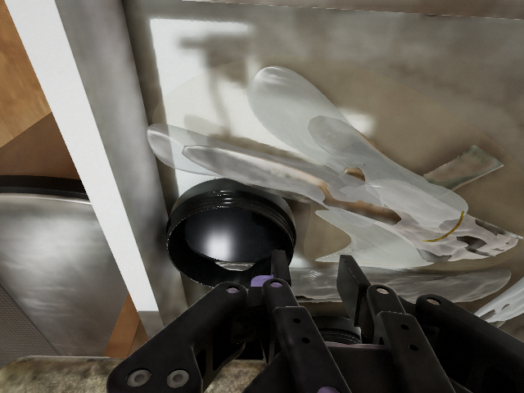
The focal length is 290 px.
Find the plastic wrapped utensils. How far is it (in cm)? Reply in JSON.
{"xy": [327, 124], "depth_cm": 16.5}
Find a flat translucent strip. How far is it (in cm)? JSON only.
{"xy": [472, 164], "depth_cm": 17.4}
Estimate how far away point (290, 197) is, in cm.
17.8
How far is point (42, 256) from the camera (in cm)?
37.1
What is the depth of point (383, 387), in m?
0.077
